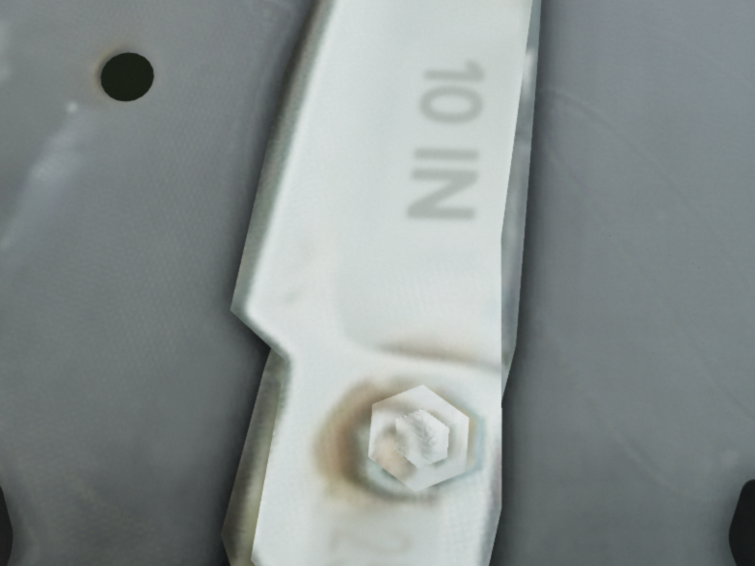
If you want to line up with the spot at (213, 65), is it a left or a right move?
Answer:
From what I can see, left.
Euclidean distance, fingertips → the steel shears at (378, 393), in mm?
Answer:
Distance is 15 millimetres.
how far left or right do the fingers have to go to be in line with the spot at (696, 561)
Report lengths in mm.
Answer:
I'd say 47 millimetres right.
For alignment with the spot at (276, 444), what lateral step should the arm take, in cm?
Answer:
1.2 centimetres left or so.
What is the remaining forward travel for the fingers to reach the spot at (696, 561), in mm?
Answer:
Looks like 9 millimetres.
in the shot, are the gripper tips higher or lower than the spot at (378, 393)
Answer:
The gripper tips are lower in the shot.
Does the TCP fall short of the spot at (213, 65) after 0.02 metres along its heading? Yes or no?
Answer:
yes
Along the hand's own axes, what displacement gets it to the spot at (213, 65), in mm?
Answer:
It's 25 millimetres left, 44 millimetres up and 54 millimetres forward in the gripper's frame.
